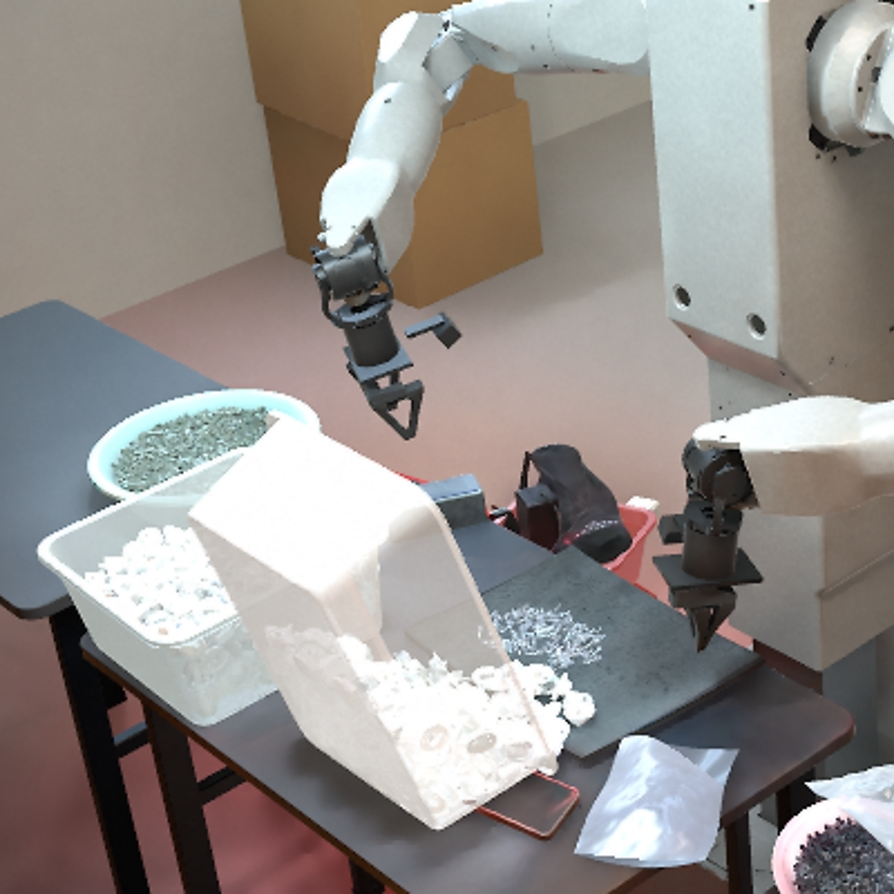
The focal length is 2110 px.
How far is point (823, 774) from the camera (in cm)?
273.9
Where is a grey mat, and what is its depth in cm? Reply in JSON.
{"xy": [664, 673], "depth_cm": 231.9}
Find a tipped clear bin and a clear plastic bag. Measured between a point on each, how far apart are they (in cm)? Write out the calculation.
Tipped clear bin: at (385, 676), depth ≈ 199.5 cm
Clear plastic bag: at (892, 796), depth ≈ 205.7 cm
Difference across the image ≈ 50.4 cm
Depth difference = 205.7 − 199.5 = 6.2 cm
Straight-line distance = √(difference across the image² + depth difference²) = √(50.4² + 6.2²) = 50.8 cm
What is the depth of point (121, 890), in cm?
282.3
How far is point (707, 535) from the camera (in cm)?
218.0
